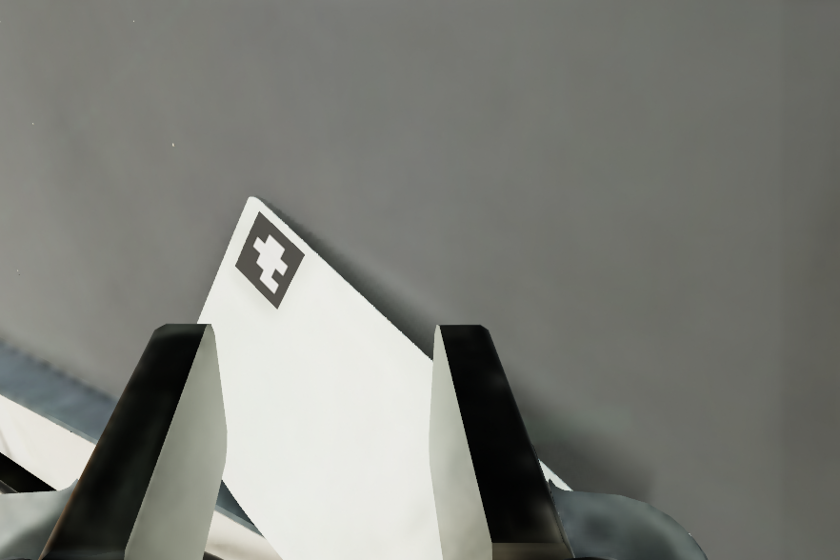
The axial distance from the jaws to the surface at (x=320, y=510) is 7.0 centimeters.
In gripper coordinates, the vertical delta from the gripper's pointing axis to the surface at (x=320, y=510) is 9.6 centimeters down.
To bring the jaws onto the surface at (x=787, y=178) vertically in the wrist view, the gripper should travel 1.7 centimeters up.
The side of the gripper that the surface at (x=787, y=178) is on is the right.
The fingertips would draw even with the surface at (x=787, y=178) after a forward move of 3.3 centimeters.
